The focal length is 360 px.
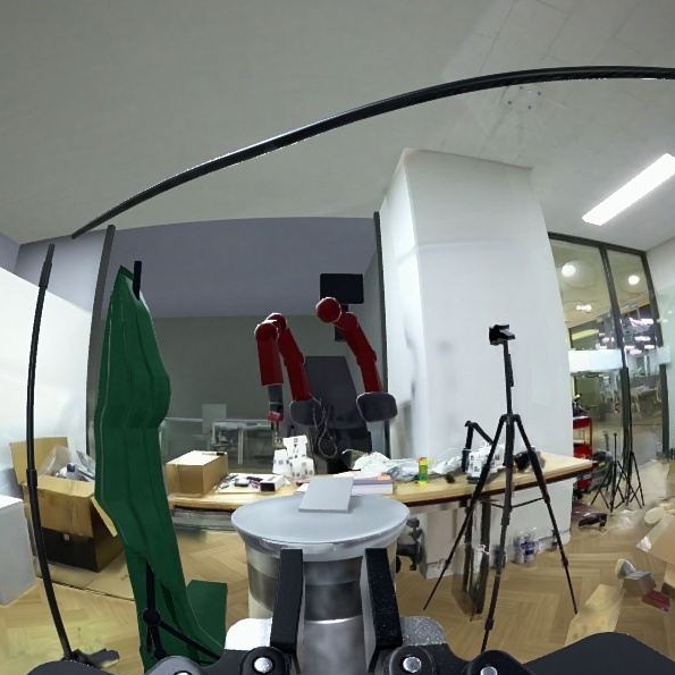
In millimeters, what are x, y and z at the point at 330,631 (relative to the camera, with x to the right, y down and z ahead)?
(-2, 130, 119)

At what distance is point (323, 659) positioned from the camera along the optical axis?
115 millimetres

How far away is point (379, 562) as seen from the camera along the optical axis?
0.092m

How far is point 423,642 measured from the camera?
0.065 meters

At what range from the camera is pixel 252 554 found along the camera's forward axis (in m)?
0.140

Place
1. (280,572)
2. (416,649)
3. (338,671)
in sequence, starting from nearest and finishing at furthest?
(416,649) < (280,572) < (338,671)

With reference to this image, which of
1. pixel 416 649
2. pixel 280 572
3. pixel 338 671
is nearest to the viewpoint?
pixel 416 649

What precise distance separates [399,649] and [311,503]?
0.123 m

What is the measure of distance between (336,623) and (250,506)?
0.082 meters

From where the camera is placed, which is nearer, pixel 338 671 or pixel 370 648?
pixel 370 648

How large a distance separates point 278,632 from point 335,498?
0.117 meters

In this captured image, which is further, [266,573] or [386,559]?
[266,573]

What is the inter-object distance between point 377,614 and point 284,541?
6.1cm

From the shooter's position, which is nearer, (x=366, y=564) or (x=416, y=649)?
(x=416, y=649)

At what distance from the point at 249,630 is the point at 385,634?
0.035 meters

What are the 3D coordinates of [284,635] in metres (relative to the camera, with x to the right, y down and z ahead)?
(-0.013, 0.073, 0.065)

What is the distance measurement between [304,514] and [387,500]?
0.159 ft

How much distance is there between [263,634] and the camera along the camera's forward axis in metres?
0.067

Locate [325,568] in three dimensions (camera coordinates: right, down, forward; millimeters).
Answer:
(-5, 96, 125)

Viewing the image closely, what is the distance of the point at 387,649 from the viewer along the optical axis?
6.4cm

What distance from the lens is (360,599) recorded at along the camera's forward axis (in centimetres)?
12.7

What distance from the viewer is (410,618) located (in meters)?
0.073

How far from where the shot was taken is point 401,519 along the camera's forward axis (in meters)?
0.149
